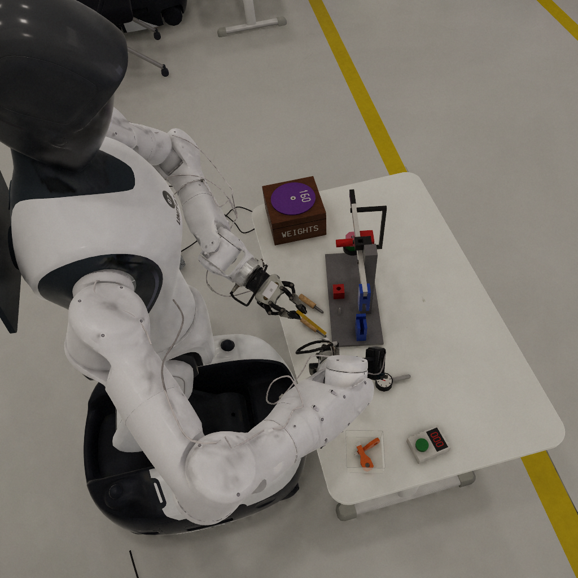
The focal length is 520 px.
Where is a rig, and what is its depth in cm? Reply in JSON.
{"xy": [360, 300], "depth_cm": 125.5}
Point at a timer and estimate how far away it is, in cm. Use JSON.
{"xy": [425, 448], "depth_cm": 121.4}
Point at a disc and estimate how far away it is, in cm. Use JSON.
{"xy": [281, 195], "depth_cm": 162.8}
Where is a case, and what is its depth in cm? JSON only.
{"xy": [290, 229], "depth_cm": 160.3}
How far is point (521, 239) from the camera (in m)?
2.444
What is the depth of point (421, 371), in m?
1.367
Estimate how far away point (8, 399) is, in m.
2.186
